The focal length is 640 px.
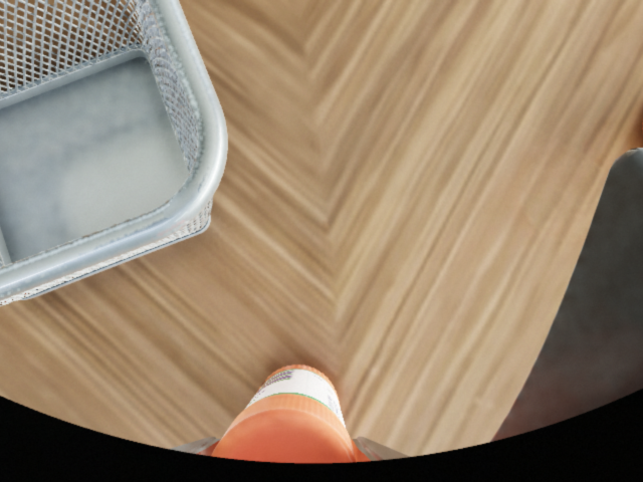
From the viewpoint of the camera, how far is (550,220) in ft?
0.719

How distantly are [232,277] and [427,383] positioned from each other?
74mm

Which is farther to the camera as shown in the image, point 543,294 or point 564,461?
point 543,294

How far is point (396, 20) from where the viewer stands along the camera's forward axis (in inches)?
8.93

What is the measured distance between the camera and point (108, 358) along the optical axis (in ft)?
0.697

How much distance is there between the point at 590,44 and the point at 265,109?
0.380ft

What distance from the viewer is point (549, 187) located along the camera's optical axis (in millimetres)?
220

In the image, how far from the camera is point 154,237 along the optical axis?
109mm

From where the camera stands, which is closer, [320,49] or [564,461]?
[564,461]

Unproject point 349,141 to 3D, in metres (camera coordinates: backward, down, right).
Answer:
(-0.222, -0.034, 0.010)

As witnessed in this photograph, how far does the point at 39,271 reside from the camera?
0.350 ft

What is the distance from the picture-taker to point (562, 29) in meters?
0.227

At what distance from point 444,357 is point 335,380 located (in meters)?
0.037

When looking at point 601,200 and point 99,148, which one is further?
point 99,148

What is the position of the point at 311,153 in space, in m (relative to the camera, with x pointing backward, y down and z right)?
(-0.221, -0.030, -0.003)

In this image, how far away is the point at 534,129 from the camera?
0.223m

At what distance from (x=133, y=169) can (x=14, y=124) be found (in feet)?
0.144

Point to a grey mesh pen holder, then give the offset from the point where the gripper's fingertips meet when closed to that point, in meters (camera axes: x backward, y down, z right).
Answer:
(125, 178), offset (-0.087, -0.065, -0.059)
